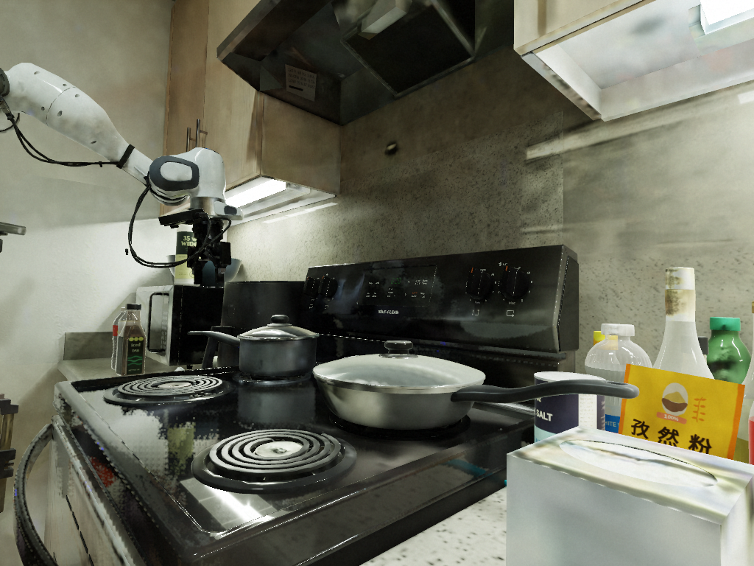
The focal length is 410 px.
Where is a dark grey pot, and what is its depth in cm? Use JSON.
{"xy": [283, 354], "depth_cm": 92.2}
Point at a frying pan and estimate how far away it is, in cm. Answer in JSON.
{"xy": [353, 406], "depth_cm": 54.9}
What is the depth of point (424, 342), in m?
0.918
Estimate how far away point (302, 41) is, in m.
1.150
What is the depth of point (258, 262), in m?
1.716
